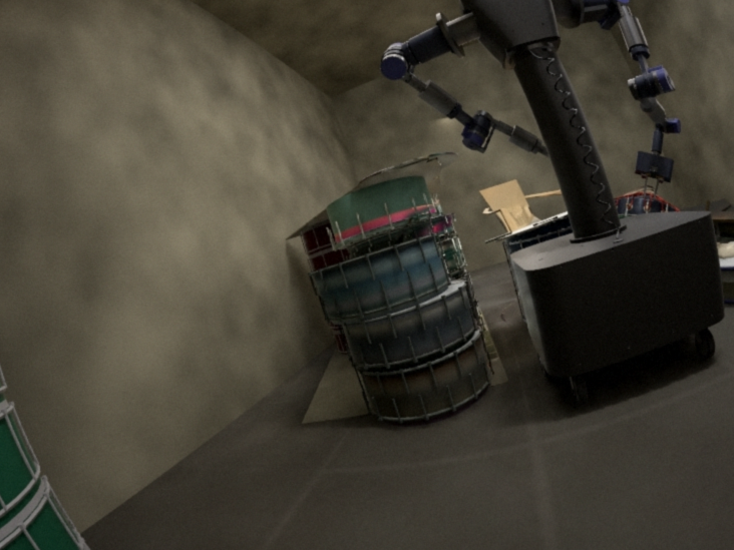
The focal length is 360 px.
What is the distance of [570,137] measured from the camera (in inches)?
33.81

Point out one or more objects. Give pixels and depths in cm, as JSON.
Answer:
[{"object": "beige chair", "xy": [502, 196], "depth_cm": 242.9}]

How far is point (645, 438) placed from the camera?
0.560 metres

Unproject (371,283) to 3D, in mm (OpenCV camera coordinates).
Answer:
(13, 23, 1037)

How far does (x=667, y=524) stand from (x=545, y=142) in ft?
3.312

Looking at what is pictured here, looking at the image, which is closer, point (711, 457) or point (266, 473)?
point (711, 457)

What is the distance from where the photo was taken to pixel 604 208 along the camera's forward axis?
85.7 cm

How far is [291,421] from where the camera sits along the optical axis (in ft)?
4.558

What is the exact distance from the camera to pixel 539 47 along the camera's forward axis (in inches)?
32.93

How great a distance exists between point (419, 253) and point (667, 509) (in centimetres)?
91.2

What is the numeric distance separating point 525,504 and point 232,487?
0.851m

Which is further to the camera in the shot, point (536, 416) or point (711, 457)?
point (536, 416)

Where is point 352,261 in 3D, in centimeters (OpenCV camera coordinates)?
(-4.1, -3.7, 102.4)

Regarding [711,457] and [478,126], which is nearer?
[711,457]

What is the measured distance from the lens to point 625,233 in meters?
0.791

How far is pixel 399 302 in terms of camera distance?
1.049 m

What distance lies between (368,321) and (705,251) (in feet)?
3.162

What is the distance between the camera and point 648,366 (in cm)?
81.4
